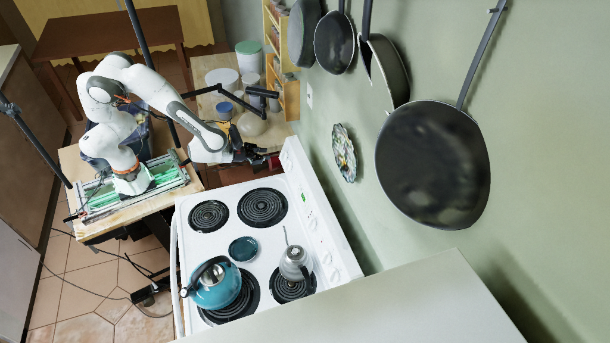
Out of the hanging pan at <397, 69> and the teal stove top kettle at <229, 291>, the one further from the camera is the teal stove top kettle.
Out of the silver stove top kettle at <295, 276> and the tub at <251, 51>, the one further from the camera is the tub.
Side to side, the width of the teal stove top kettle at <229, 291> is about 19 cm.
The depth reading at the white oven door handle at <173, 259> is 149 cm.
